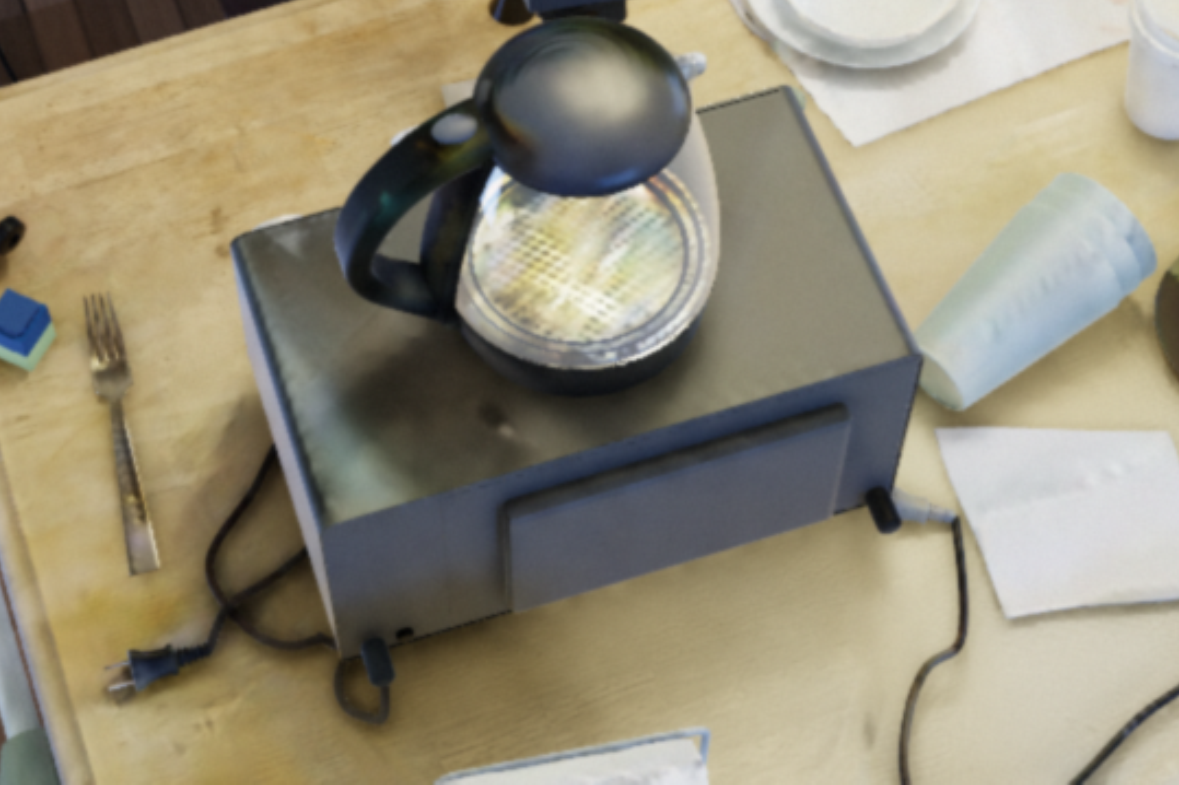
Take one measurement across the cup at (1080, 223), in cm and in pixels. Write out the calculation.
Physical size ≈ 8.6 cm
Edge pixels: (1047, 187), (1139, 286)
Apparent size = sqrt((1139 - 1047)^2 + (286 - 187)^2) = 135 px
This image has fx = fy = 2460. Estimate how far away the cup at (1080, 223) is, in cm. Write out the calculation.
Distance from the camera = focal length * physical size / apparent size = 2460 * 8.6 / 135 = 156.7 cm
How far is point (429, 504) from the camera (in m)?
1.37
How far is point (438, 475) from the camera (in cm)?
136.4
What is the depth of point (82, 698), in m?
1.52
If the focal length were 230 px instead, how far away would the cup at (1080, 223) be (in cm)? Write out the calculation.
Distance from the camera = focal length * physical size / apparent size = 230 * 8.6 / 135 = 14.7 cm
